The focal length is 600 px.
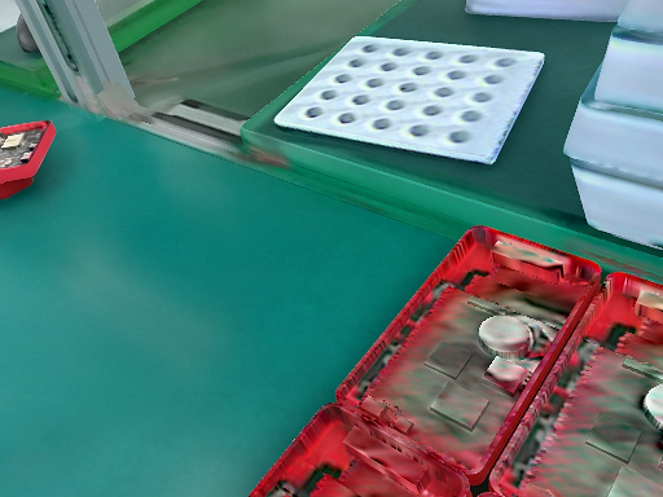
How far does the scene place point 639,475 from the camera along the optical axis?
8.60 inches

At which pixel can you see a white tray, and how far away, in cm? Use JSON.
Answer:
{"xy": [352, 97], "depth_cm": 43.5}

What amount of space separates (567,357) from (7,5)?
0.727 metres

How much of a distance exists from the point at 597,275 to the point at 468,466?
11.3cm

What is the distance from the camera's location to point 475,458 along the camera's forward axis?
0.769 ft

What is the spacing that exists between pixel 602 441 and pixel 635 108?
137mm

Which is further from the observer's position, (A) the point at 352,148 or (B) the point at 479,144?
(A) the point at 352,148

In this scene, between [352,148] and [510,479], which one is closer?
[510,479]

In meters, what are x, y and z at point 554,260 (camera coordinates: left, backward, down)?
(-0.110, -0.296, 0.006)

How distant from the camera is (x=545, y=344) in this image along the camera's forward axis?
0.265 m

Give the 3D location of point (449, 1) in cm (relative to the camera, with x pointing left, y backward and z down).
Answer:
(-10.6, -53.8, -22.1)

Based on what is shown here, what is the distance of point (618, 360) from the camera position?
10.04 inches

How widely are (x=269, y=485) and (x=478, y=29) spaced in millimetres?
402

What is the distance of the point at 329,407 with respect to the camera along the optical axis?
254 mm

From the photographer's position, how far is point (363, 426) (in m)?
0.250

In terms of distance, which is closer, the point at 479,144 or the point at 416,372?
the point at 416,372

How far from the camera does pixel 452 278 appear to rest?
0.999ft

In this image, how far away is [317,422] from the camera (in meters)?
0.252
